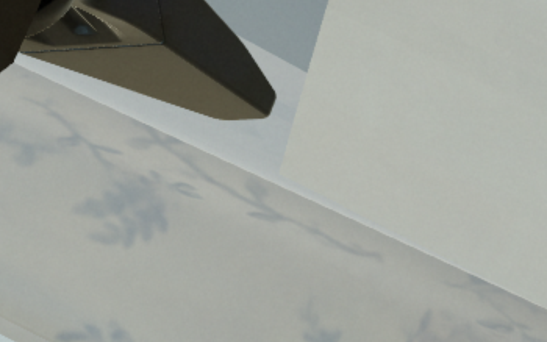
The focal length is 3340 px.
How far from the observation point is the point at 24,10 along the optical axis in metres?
0.421

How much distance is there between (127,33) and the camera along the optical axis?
47.0 cm

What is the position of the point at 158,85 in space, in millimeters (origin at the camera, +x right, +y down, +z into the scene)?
(-17, -13, 493)

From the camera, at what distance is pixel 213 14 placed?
48.3 centimetres

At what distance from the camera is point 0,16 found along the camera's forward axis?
0.417 meters

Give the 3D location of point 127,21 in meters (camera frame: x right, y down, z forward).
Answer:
(-0.020, -0.021, 0.463)

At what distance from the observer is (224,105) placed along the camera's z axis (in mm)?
498

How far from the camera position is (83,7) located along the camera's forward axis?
1.494 feet

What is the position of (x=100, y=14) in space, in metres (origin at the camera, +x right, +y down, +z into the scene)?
(-0.024, -0.022, 0.460)

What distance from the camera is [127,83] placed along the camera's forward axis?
1.626 ft

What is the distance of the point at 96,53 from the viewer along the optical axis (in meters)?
0.483

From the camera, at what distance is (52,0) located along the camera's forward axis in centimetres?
42.9
